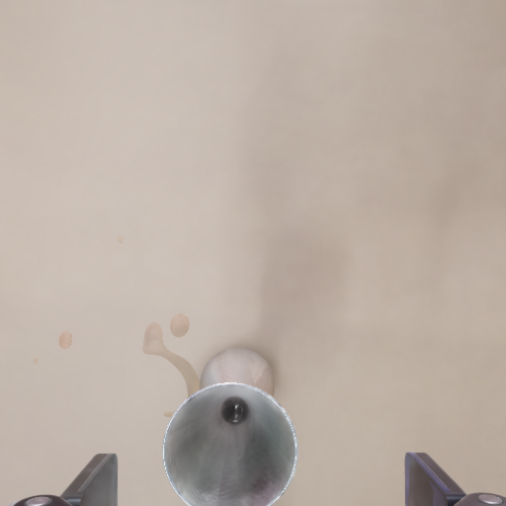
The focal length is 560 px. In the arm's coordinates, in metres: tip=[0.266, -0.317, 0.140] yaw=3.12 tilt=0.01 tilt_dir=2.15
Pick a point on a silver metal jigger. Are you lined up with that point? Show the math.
Silver metal jigger: at (203, 455)
Spot straight below the gripper: (257, 422)
Offset right in the image ≈ -0.022 m
Offset up in the image ≈ -0.007 m
Image right, in the arm's axes = (cos(yaw), sin(yaw)) = (cos(3.12), sin(3.12)) = (-1.000, 0.022)
Image up, in the arm's axes = (-sin(yaw), cos(yaw)) = (-0.022, -1.000)
Move = offset right × image right + offset up × image up = -0.022 × (-1.000, 0.022) + (-0.007) × (-0.022, -1.000) = (0.022, 0.007) m
Target = tip + move = (0.266, -0.317) + (0.022, 0.007) = (0.288, -0.310) m
Distance to move = √(0.022² + 0.007²) = 0.023 m
Lined up (within 0.02 m)? 0.023 ≥ 0.02, so no
